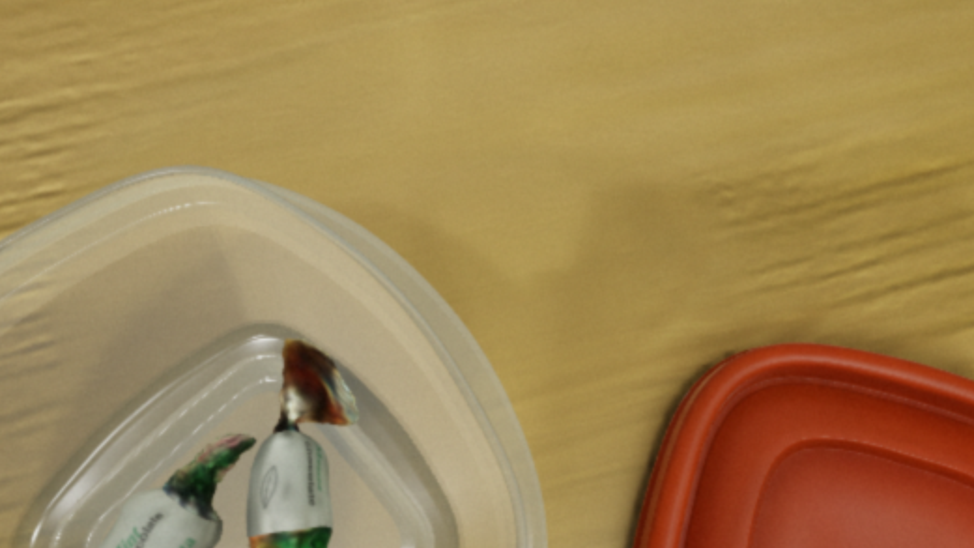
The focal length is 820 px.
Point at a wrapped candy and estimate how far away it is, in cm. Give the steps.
Pixel: (279, 492)
Edge pixels: (251, 467), (328, 481)
Span in the image = sqrt((328 - 251)**2 + (481 - 467)**2) = 78 px
Physical span ~ 1.8 cm
Distance = focal length * physical span / span in the image = 820 * 1.8 / 78 = 18.9 cm
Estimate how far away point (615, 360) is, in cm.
21.1
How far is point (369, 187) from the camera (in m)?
0.231
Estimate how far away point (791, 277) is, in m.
0.220
